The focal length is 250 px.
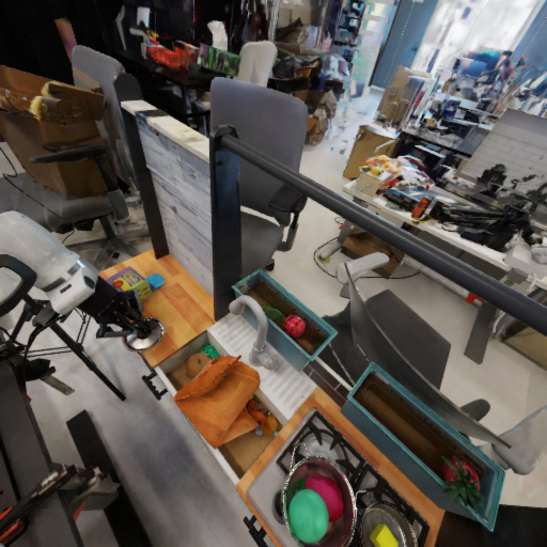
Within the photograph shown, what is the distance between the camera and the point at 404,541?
1.448ft

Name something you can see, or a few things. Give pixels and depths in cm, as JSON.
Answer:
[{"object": "light stand", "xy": [72, 344], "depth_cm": 93.8}, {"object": "orange cloth", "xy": [206, 404], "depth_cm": 56.2}, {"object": "metal lid", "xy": [149, 340], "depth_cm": 61.4}, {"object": "grey faucet spout", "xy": [239, 306], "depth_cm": 57.7}, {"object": "steel pot", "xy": [340, 530], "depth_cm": 43.1}]

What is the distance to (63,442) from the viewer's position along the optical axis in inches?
37.19

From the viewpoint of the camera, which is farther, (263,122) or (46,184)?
(46,184)

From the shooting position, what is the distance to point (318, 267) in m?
1.782

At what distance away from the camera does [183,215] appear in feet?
2.169

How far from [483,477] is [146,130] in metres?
0.969

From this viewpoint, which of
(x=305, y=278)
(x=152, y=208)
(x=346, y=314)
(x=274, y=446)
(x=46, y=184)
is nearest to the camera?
(x=274, y=446)

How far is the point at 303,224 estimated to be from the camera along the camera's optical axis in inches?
83.48

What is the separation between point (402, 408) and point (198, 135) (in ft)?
2.207

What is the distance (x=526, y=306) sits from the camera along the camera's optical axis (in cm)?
21.7

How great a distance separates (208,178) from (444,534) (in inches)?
32.24

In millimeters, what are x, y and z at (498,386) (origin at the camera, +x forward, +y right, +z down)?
(1330, 1216, 609)

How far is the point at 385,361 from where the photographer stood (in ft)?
1.831

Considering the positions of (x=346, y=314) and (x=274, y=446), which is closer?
(x=274, y=446)

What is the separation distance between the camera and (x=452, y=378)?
52.19 inches

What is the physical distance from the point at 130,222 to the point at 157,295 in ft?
4.518

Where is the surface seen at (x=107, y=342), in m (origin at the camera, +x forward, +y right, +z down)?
(1.226, -0.828, 0.343)
